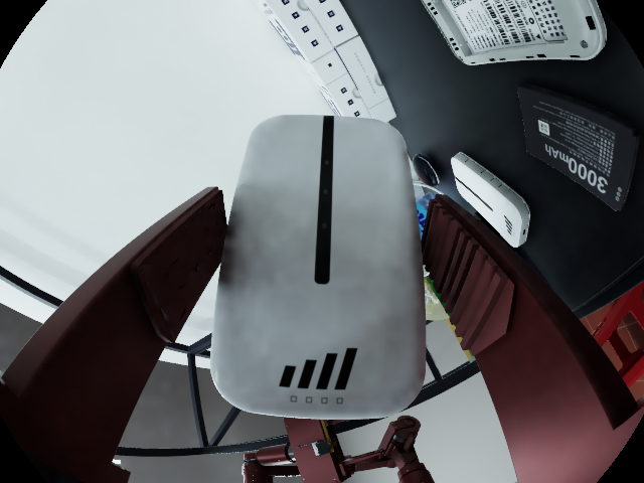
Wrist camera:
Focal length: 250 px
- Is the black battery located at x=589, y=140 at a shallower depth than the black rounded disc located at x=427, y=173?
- Yes.
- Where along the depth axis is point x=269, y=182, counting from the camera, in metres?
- 0.079 metres.
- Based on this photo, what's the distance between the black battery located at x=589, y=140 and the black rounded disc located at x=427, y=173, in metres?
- 0.266 metres.
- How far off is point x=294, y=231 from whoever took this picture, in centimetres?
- 7.3 centimetres.
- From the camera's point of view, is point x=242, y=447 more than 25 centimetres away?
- Yes.
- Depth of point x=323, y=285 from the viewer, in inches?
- 2.6 inches.
